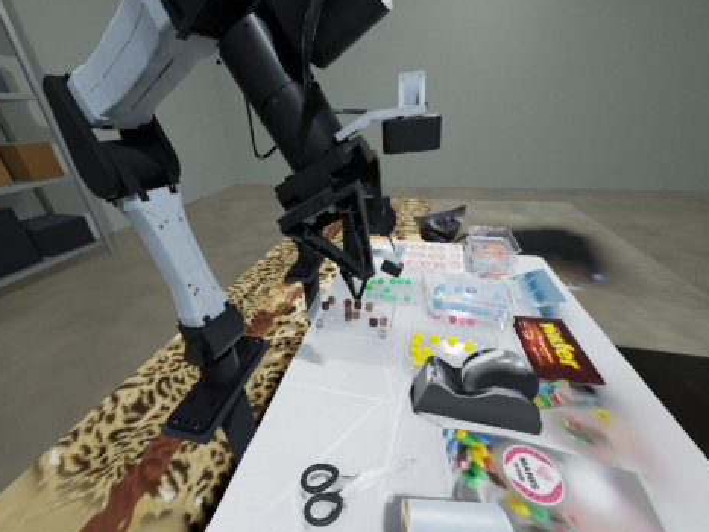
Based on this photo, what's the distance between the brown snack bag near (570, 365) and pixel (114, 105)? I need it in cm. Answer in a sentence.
The actual distance between the brown snack bag near (570, 365) and pixel (114, 105) is close to 76.3 cm.
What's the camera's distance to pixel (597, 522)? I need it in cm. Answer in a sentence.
In this image, the depth of pixel (597, 522) is roughly 32.1 cm.
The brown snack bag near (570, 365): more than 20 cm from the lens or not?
yes
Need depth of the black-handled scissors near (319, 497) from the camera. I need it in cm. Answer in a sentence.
From the viewpoint of this photo, the black-handled scissors near (319, 497) are 35.9 cm away.
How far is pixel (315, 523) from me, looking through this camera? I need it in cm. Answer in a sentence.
The depth at pixel (315, 523) is 33.7 cm.
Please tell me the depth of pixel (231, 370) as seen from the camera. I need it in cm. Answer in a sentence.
Relative to the camera, pixel (231, 370) sits at a depth of 48.1 cm.
